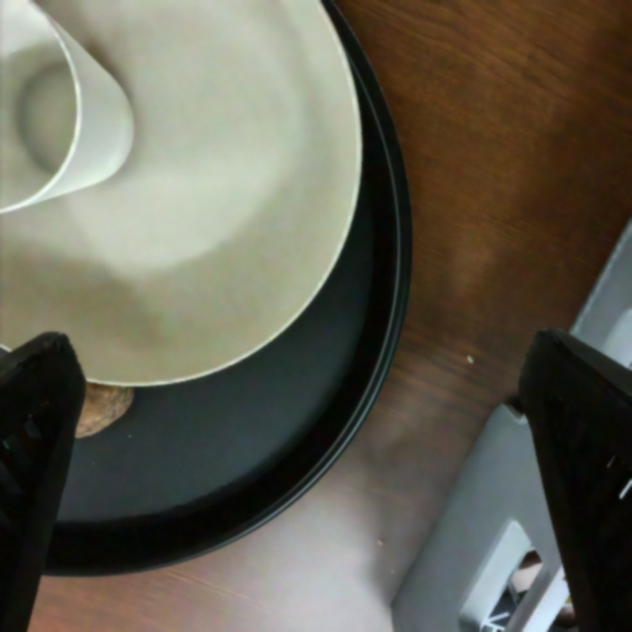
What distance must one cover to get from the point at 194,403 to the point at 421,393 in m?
0.128

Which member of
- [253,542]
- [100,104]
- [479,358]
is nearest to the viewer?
[100,104]

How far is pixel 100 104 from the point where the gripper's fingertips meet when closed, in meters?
0.146

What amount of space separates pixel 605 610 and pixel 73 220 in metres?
0.266

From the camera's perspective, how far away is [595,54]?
25.5 cm

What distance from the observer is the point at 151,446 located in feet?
0.985

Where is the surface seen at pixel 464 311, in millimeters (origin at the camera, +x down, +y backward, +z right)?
(-2, -286, 81)

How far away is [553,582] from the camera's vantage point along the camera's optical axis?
0.678ft

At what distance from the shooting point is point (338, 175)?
23.6 cm

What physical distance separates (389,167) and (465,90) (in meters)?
0.059

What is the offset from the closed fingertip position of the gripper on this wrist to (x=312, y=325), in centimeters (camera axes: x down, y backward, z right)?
(-0.3, -17.9, 0.1)

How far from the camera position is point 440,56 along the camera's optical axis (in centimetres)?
25.5

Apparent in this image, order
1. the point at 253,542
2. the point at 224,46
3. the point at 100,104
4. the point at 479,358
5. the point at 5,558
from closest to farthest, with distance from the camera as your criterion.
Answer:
the point at 5,558 → the point at 100,104 → the point at 224,46 → the point at 479,358 → the point at 253,542

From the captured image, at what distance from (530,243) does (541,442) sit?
202 millimetres

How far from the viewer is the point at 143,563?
0.296 meters

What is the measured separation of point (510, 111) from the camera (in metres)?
0.261

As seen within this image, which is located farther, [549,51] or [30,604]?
[549,51]

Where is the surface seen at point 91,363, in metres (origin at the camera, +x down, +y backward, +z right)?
(0.022, -0.246, -0.105)

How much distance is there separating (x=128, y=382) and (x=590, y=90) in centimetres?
26.2

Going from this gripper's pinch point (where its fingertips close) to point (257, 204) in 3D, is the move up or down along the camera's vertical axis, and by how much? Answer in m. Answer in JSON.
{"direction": "up", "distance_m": 0.064}

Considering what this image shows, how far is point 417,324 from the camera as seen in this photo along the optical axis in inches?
11.33

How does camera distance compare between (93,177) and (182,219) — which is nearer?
(93,177)

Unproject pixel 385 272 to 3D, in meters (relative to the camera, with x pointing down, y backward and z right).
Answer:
(-0.022, -0.265, 0.035)

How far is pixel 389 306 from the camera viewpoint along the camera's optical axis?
262mm

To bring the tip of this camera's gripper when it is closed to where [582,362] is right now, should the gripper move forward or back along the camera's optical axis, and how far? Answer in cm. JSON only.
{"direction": "back", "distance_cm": 1.8}

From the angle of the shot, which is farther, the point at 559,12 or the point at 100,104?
the point at 559,12

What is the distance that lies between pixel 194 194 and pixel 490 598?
0.244 meters
